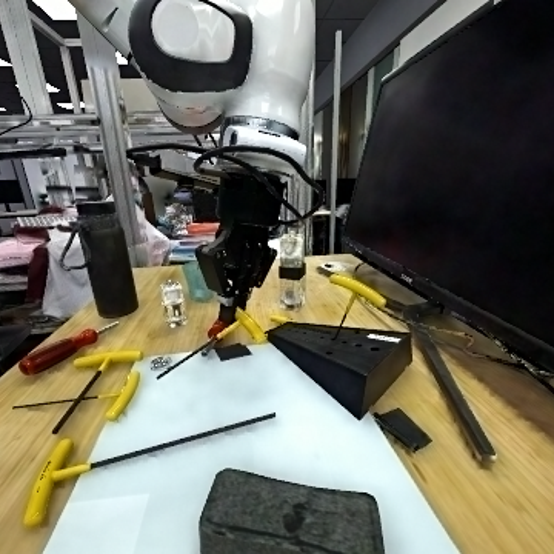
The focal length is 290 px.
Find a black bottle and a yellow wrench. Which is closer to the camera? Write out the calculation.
Black bottle: pixel (116, 297), depth ≈ 58.5 cm
Yellow wrench: pixel (260, 334), depth ≈ 32.9 cm
Comparison: 32.9 < 58.5
Closer: yellow wrench
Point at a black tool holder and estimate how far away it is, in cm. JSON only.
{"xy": [347, 368], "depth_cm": 33.3}
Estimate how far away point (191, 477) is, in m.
0.26
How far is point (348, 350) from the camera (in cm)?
37.8
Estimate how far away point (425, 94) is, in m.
0.55
